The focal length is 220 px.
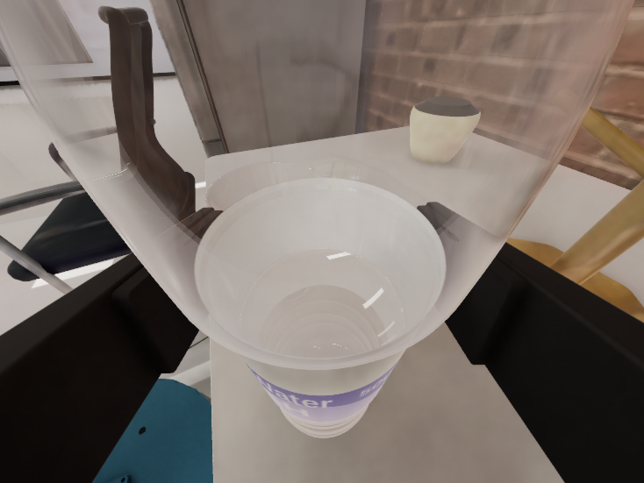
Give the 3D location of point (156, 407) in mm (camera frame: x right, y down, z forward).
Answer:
(-381, 383, 521)

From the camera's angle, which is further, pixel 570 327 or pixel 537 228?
pixel 537 228

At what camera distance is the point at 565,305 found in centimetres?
3.1

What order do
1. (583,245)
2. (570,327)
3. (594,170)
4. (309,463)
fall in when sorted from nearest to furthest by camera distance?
1. (570,327)
2. (309,463)
3. (583,245)
4. (594,170)

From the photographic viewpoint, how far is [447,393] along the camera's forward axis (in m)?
0.15

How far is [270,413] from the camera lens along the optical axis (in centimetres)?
14.6

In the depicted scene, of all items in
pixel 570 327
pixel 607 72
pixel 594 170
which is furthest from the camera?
pixel 594 170

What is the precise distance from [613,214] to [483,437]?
161 mm

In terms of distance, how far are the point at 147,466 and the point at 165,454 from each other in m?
0.03

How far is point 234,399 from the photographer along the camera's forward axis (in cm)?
15.2

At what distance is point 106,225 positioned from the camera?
0.77m

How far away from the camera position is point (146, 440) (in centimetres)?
47.9

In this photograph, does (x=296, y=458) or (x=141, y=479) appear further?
(x=141, y=479)

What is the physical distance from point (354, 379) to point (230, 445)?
0.474 ft

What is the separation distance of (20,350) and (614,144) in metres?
0.25

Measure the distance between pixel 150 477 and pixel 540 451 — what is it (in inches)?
25.61

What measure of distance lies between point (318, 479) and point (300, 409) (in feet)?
0.33

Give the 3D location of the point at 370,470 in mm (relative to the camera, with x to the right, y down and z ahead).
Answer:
(28, 130, 126)

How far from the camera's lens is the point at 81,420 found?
33 mm

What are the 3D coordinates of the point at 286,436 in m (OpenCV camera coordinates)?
(-0.021, 0.120, 0.138)

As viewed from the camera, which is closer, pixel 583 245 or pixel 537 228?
pixel 583 245

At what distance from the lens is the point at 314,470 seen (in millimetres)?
127

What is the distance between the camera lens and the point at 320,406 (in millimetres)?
60
